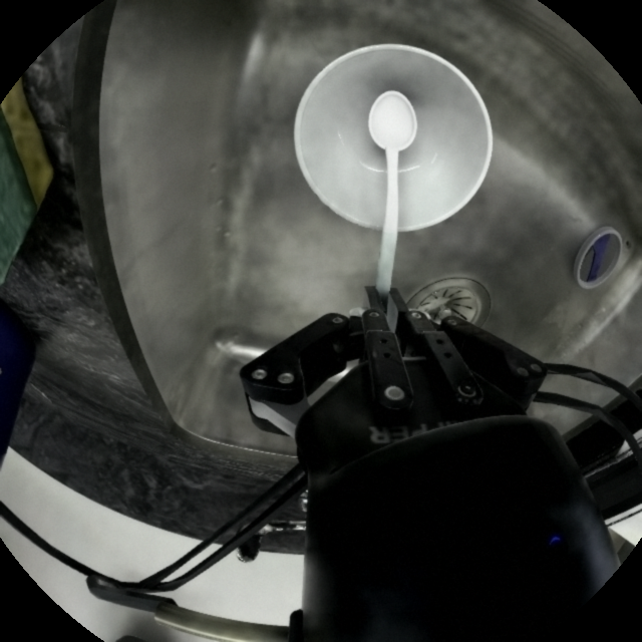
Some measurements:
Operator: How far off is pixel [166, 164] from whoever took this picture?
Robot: 4 in
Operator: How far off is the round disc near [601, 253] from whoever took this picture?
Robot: 7 in
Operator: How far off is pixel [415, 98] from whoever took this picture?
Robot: 5 in
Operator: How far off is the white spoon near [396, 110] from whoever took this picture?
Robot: 5 in
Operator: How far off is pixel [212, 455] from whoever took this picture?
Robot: 9 in
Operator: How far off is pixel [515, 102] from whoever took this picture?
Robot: 5 in
